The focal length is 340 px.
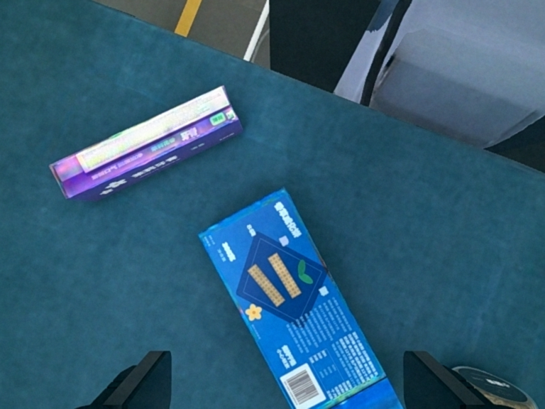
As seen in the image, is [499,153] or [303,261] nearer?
[303,261]

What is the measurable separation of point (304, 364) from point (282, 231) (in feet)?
0.436

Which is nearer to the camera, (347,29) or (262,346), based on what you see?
(262,346)

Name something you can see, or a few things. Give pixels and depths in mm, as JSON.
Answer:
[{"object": "purple box", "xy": [177, 132], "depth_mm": 330}, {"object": "blue cookie box", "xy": [265, 274], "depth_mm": 330}]

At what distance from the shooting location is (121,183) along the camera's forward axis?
361 millimetres

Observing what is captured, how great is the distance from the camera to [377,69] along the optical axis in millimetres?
520

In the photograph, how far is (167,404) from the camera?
11.9 centimetres

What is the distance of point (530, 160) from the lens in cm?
66.6

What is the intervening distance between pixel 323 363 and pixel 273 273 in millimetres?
101

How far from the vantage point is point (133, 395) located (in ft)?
0.297

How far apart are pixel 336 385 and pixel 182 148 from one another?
0.918ft

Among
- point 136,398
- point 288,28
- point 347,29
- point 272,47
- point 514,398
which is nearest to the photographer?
point 136,398

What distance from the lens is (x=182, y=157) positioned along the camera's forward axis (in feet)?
1.222

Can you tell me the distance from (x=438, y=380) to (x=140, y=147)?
312 mm

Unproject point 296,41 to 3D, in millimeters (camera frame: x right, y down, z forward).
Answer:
(39, -267, 549)

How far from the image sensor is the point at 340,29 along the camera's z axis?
18.58 inches

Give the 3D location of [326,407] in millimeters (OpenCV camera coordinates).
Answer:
(53, 199, 329)

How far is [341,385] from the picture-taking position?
1.081 feet
